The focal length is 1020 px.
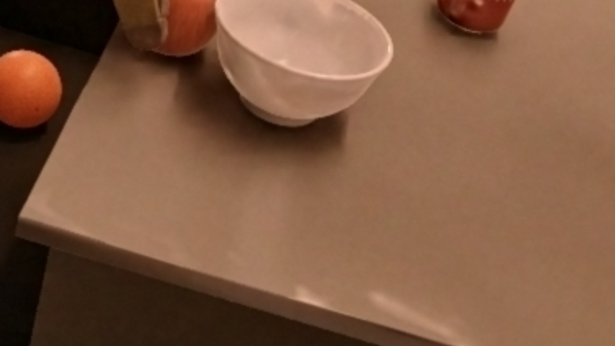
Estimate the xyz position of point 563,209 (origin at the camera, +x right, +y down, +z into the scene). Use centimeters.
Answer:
(18.3, 2.6, 75.5)

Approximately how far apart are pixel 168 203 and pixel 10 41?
582 millimetres

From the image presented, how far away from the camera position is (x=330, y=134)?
29.27 inches

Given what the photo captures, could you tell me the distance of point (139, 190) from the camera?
63.4cm

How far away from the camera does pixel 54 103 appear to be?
998 millimetres

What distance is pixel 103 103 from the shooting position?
2.272 feet

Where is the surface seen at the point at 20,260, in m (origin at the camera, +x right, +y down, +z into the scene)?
(-0.253, 0.077, 0.879)

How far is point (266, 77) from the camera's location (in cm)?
67.7

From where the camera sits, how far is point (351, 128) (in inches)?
29.85

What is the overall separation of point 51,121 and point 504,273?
0.55 m

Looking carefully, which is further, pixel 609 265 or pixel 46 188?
pixel 609 265

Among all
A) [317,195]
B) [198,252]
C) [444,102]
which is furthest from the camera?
[444,102]

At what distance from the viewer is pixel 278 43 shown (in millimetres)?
774

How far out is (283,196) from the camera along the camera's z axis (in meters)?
0.67

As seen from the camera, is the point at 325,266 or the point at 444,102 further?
the point at 444,102

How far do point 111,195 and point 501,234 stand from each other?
269 millimetres

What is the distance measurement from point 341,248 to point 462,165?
156mm
